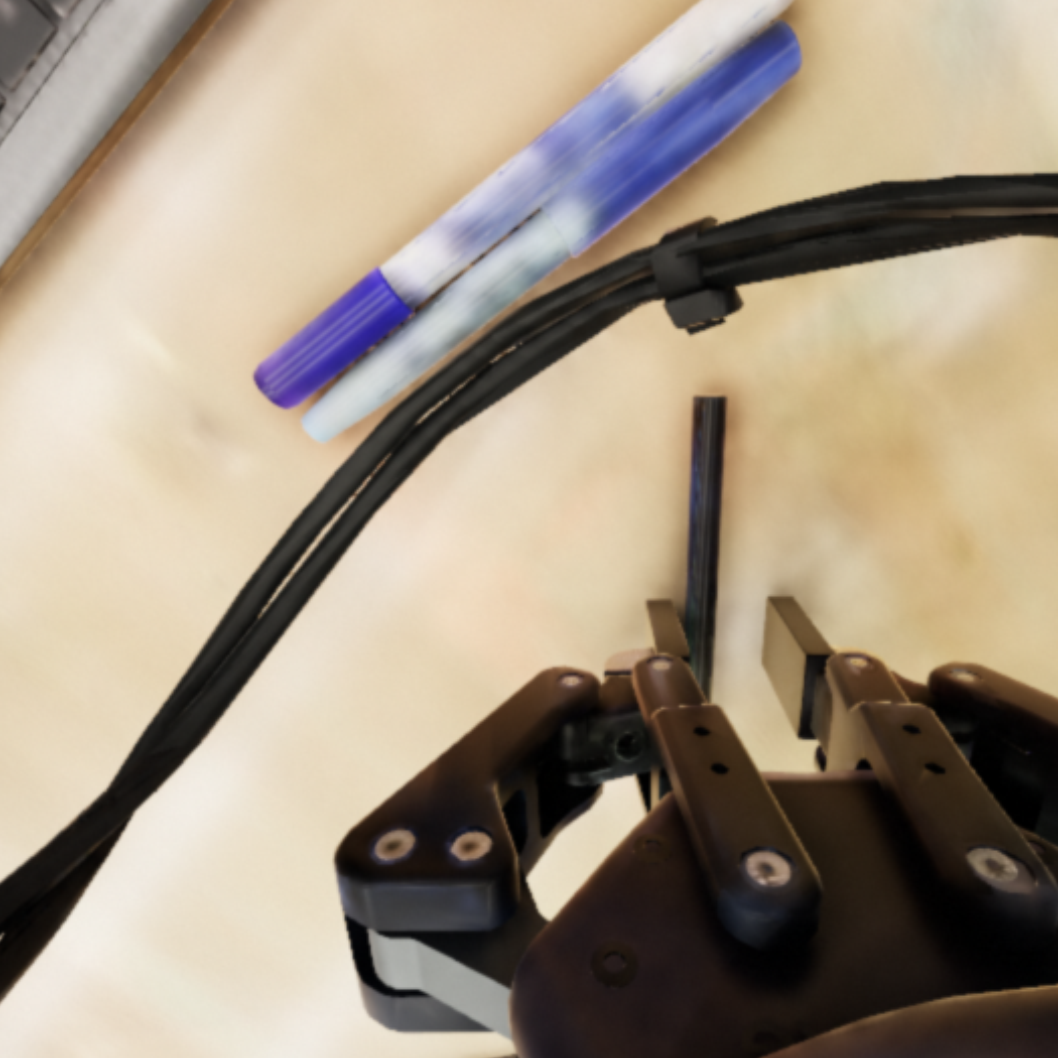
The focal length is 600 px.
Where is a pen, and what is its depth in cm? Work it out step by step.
Location: (422, 341)
Opposite edges: (306, 433), (557, 232)
Size in the image = sqrt((557 - 306)^2 + (433 - 232)^2) = 322 px
Actual size ≈ 7.4 cm
Distance = focal length * actual size / size in the image = 600 * 7.4 / 322 = 13.8 cm
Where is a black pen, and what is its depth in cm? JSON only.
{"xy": [698, 631], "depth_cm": 16.1}
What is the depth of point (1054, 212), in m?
0.07
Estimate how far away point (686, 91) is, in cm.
12.1
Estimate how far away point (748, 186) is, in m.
0.14
